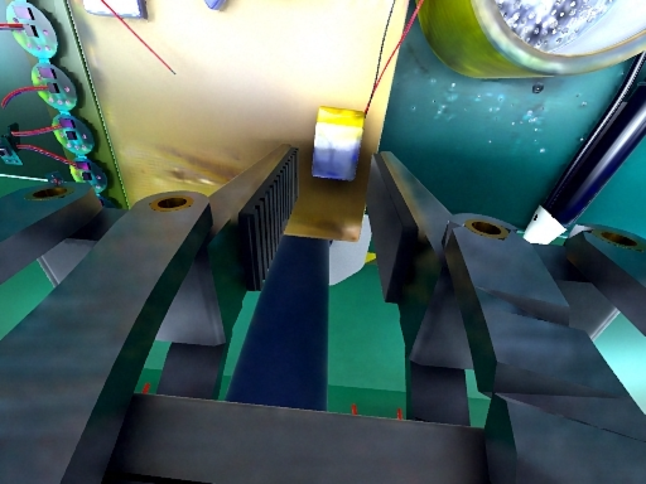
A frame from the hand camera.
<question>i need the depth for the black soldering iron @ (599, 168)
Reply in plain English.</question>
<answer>The estimated depth of the black soldering iron @ (599, 168) from the camera is 0.147 m.</answer>
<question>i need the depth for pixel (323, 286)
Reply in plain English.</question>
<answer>The estimated depth of pixel (323, 286) from the camera is 0.655 m.</answer>
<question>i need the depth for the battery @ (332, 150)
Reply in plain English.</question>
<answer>The estimated depth of the battery @ (332, 150) from the camera is 0.115 m.</answer>
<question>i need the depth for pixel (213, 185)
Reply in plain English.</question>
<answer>The estimated depth of pixel (213, 185) from the camera is 0.131 m.</answer>
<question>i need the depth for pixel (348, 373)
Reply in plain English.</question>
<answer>The estimated depth of pixel (348, 373) from the camera is 1.523 m.</answer>
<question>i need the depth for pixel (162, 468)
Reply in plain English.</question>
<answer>The estimated depth of pixel (162, 468) from the camera is 0.018 m.</answer>
